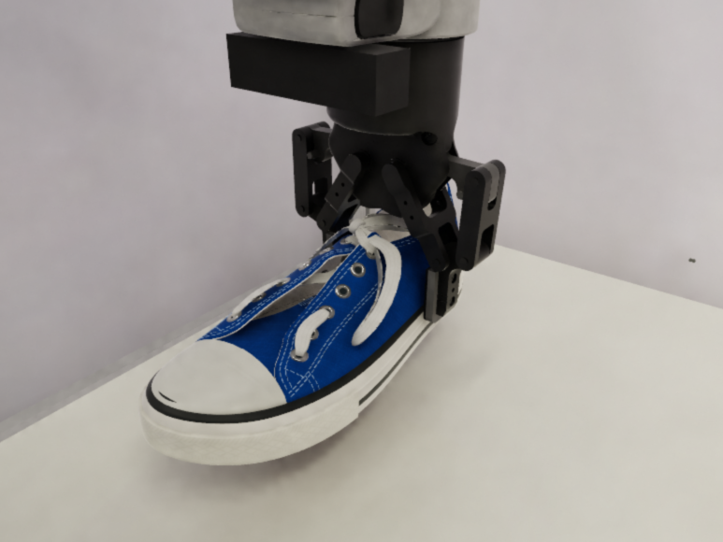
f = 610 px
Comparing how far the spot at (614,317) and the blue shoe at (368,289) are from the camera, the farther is the spot at (614,317).
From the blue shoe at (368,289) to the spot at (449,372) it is 117 millimeters.
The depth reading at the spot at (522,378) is 423 millimeters.
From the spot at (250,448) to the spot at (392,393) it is 146 millimeters.
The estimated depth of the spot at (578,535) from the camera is 308 millimeters.
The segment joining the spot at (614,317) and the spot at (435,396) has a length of 190 millimeters.
